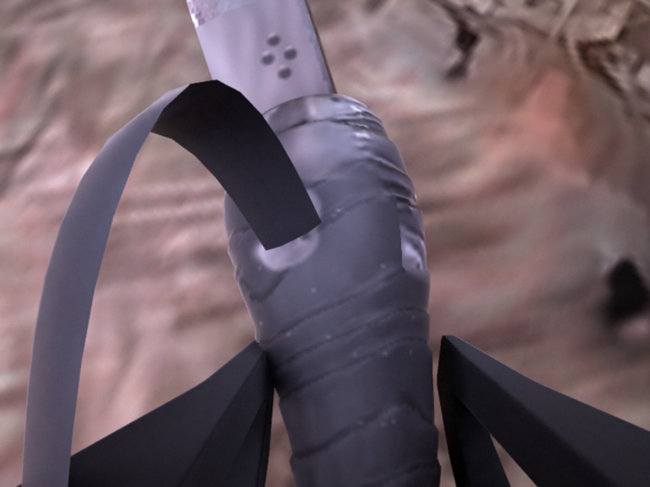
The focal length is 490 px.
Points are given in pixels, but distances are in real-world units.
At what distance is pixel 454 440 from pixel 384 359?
29 mm

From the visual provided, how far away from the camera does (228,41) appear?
132mm

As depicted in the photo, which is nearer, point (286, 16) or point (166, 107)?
point (166, 107)

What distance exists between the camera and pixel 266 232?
88 millimetres

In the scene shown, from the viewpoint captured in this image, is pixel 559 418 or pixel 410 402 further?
pixel 410 402

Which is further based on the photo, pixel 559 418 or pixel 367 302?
pixel 367 302

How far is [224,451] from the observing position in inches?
2.68

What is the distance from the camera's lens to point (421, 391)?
3.68 inches

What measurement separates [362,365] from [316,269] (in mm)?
19

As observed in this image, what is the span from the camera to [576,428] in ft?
0.21

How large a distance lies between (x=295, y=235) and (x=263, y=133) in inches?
0.91

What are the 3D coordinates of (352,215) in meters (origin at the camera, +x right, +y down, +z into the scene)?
(0.005, -0.005, 0.093)

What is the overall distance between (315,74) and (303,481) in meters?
0.09

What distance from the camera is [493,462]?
3.81 inches

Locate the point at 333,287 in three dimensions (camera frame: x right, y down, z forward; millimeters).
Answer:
(1, 8, 91)

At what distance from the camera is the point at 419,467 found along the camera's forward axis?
8.9 centimetres

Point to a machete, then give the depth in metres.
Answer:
[291, 150], 0.099 metres

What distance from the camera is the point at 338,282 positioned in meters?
0.09
